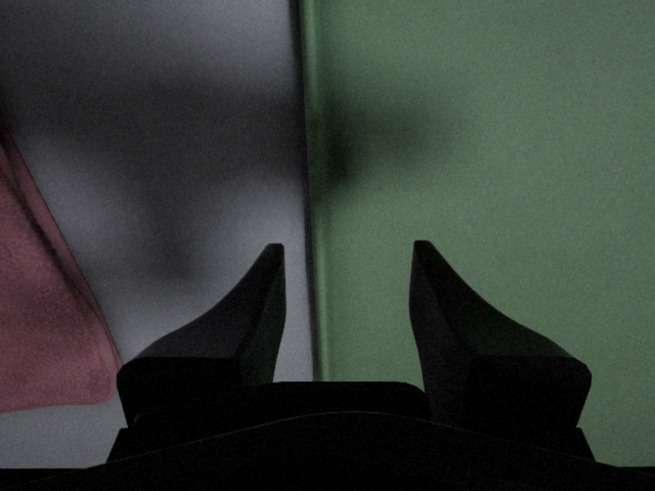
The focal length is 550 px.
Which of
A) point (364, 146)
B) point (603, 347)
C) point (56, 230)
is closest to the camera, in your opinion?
point (364, 146)

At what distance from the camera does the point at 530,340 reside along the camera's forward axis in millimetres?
108

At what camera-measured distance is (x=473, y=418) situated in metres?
0.11

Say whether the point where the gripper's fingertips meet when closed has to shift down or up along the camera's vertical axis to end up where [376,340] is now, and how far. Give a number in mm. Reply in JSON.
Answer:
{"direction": "down", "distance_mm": 37}

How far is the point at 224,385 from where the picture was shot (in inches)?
4.14

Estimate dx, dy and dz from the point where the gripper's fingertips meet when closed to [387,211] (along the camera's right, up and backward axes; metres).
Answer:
(0.018, 0.023, -0.050)

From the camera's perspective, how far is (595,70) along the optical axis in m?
0.19

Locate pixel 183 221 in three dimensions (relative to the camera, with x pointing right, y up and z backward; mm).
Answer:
(-61, 10, -233)

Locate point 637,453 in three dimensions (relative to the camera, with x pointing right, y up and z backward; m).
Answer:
(0.180, -0.121, -0.313)

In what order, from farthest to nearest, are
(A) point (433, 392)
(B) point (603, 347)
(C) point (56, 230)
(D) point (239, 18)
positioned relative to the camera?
1. (B) point (603, 347)
2. (C) point (56, 230)
3. (D) point (239, 18)
4. (A) point (433, 392)

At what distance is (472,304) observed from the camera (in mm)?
127

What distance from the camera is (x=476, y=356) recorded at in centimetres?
9.9

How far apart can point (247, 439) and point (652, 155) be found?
19.2cm

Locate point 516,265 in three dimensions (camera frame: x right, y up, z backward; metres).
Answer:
(0.082, -0.009, -0.237)

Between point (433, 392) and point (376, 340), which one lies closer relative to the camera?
point (433, 392)

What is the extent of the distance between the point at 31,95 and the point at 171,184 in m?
0.06

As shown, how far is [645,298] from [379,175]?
138 millimetres

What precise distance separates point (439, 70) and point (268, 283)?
101 mm

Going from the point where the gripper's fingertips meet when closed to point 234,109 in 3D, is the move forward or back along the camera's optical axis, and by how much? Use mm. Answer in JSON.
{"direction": "forward", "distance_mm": 30}

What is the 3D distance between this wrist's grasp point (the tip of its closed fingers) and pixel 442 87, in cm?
7.6

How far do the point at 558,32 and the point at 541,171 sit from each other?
5.2 centimetres

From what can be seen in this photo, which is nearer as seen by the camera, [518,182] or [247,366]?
[247,366]

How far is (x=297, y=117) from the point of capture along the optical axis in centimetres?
20.4

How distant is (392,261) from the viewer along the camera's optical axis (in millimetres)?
238

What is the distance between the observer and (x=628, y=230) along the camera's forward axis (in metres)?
0.22

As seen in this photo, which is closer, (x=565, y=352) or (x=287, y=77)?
(x=565, y=352)
